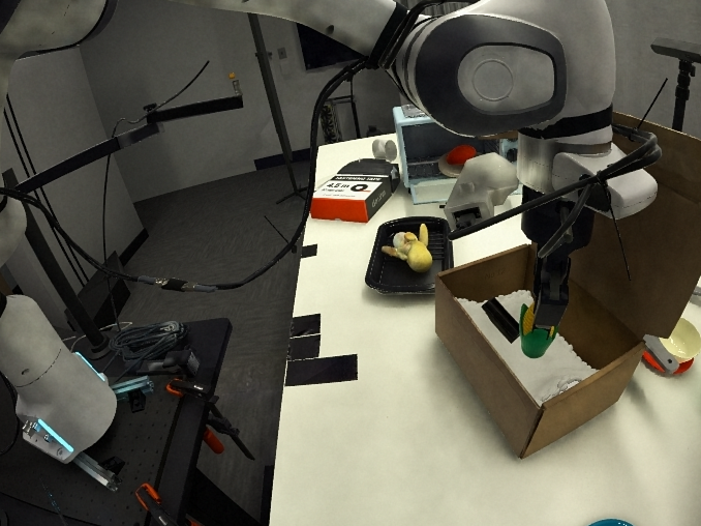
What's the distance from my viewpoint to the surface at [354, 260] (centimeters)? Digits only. 75.0
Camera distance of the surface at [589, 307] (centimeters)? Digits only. 39.4
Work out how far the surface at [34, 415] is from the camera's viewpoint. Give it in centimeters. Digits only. 37.2
